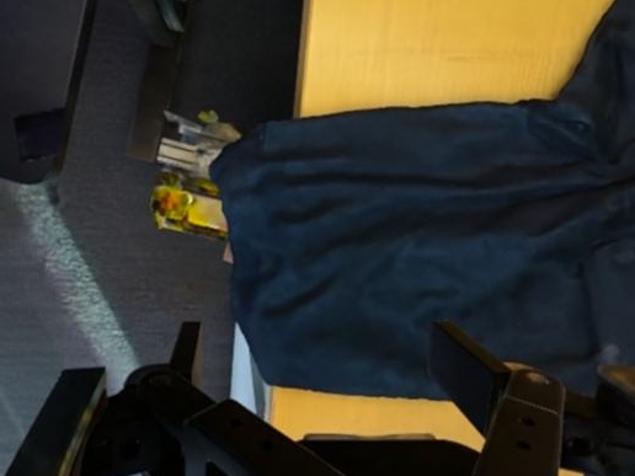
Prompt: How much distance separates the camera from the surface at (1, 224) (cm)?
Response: 86.3 cm.

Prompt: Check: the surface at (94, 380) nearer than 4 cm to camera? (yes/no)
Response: No.

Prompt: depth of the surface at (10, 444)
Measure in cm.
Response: 97.0 cm.

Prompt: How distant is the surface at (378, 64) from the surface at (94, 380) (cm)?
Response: 25.4 cm.

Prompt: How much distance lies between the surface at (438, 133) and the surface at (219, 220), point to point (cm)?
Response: 44.7 cm.

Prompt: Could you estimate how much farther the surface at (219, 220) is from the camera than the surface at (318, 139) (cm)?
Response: 38.7 cm.

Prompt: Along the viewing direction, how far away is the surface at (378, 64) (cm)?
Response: 27.6 cm.

